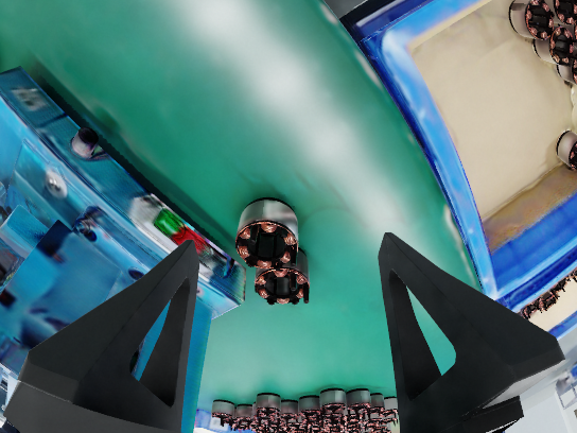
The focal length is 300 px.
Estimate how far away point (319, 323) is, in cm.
34.2
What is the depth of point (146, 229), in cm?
19.2
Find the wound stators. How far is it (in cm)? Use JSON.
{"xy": [571, 69], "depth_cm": 22.0}
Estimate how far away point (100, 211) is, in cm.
18.1
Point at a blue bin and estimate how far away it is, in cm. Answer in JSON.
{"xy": [450, 176], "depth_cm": 22.1}
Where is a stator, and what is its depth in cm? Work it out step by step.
Pixel: (278, 289)
Opposite edges: (254, 276), (309, 276)
Apparent size = 309 − 254 = 55 px
Real size ≈ 4.7 cm
Distance from the camera = focal length × real size / apparent size = 300 × 4.7 / 55 = 25.6 cm
